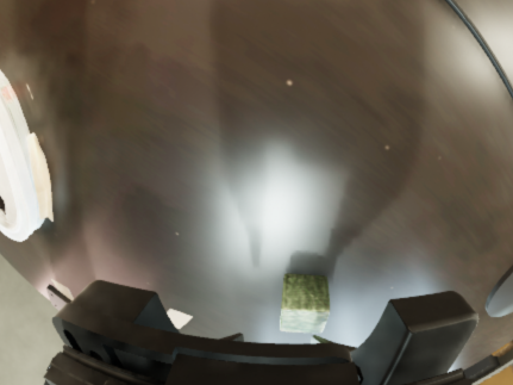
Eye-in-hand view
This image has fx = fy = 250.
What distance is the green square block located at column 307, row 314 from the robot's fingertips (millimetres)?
27 millimetres
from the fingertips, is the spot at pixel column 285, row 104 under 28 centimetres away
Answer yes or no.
yes
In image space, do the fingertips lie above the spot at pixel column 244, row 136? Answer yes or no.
no
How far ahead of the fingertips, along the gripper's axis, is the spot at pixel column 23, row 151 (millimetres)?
10 millimetres
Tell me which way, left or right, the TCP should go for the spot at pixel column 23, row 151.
left
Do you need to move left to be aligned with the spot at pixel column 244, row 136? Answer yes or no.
yes
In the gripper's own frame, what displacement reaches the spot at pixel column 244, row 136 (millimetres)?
left 14 millimetres; up 120 millimetres; forward 13 millimetres
